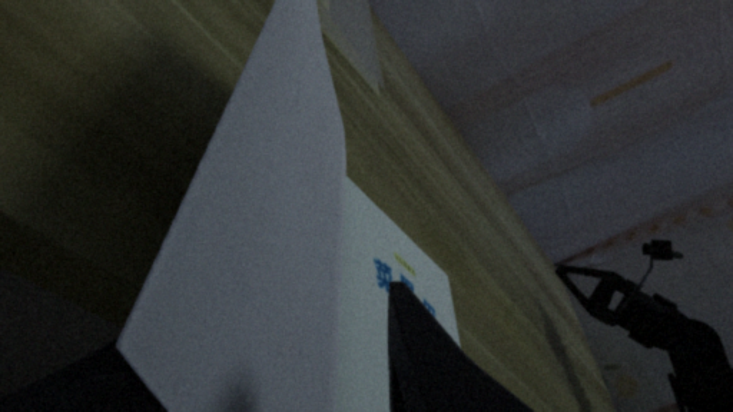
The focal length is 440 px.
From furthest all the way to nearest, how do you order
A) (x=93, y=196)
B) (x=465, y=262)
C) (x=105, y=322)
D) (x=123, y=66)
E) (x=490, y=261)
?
(x=105, y=322) > (x=490, y=261) > (x=465, y=262) > (x=123, y=66) > (x=93, y=196)

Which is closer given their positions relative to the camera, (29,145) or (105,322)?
(29,145)

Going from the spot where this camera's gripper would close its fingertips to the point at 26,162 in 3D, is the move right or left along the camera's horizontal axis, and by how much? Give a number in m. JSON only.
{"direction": "left", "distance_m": 0.089}

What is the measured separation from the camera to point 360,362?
0.691ft

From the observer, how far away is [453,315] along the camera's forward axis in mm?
340

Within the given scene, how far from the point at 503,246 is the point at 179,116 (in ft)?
1.786

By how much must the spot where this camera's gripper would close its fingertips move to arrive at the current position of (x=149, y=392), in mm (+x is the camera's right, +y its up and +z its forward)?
(-17, -3, -33)

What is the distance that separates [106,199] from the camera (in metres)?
0.145

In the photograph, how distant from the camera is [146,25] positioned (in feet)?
0.665

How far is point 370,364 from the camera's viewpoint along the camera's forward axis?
0.217 m

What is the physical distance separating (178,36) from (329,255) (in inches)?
5.40

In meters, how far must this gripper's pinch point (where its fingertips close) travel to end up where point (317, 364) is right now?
0.060

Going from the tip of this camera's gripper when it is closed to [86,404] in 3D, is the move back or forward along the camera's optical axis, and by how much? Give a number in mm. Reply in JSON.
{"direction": "back", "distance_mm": 45}

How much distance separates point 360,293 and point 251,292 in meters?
0.148

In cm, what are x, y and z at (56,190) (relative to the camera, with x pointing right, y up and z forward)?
(-9.4, 0.5, 13.2)

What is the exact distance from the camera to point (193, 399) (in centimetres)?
6.7

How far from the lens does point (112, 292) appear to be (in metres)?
0.140

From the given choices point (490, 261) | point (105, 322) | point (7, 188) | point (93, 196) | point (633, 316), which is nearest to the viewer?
point (7, 188)

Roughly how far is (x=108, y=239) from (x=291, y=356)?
2.82 inches

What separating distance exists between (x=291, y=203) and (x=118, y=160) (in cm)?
6.9

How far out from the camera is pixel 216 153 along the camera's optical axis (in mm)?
78

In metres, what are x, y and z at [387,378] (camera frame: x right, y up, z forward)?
(0.011, -0.088, 0.224)

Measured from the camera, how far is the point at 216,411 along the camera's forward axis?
0.074m

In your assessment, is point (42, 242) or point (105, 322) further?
point (105, 322)

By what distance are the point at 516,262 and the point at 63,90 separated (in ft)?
2.076

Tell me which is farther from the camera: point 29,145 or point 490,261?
point 490,261

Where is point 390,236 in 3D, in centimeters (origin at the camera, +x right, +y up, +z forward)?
(1.7, -2.2, 30.8)
